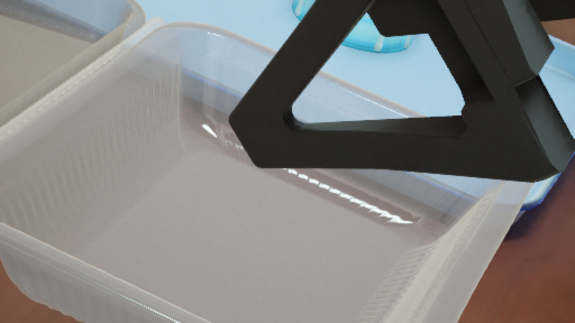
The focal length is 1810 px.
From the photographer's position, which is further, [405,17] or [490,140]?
[405,17]

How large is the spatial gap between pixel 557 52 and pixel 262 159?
57.2 centimetres

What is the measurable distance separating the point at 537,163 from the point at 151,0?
1.791 feet

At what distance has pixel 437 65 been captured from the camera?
935 millimetres

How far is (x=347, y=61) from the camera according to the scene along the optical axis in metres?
0.908

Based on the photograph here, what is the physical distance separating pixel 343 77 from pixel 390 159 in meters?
0.486

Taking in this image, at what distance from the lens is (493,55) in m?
0.373

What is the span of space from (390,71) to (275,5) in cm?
7.6

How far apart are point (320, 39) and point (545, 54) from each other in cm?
5.0

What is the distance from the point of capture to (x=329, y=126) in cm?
41.4

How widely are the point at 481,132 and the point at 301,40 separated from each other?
1.87 inches

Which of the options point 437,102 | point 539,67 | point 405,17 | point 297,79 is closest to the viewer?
point 539,67

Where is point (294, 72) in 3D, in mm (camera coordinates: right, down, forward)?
(2, -20, 408)

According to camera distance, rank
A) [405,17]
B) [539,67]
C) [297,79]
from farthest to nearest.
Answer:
[405,17], [297,79], [539,67]

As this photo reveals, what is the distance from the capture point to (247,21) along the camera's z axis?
3.004ft

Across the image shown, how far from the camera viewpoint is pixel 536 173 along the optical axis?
380 mm

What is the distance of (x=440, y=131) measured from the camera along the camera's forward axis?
1.297ft

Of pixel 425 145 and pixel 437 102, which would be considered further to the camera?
pixel 437 102

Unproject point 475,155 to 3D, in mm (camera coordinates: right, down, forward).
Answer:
(40, -1, 388)

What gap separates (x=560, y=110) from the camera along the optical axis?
3.050ft

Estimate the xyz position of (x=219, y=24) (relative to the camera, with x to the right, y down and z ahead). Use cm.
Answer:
(-3.4, -6.9, 90.3)

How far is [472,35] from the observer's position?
14.68 inches

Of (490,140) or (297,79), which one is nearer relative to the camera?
(490,140)
